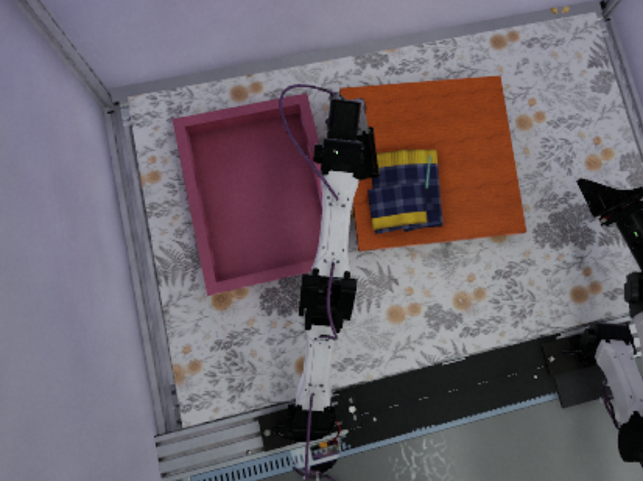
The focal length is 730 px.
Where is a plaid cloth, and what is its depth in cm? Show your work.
Position in the image: (399, 181)
Edge pixels: (400, 149), (407, 231)
Size in the image = √((407 - 400)² + (231 - 149)²) = 82 px
Physical size ≈ 17.5 cm
Distance = focal length · physical size / size in the image = 730 · 17.5 / 82 = 155.8 cm
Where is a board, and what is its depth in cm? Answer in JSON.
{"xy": [475, 173], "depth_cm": 156.7}
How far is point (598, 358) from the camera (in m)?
1.431
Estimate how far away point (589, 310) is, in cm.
160.4
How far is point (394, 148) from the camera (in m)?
1.558
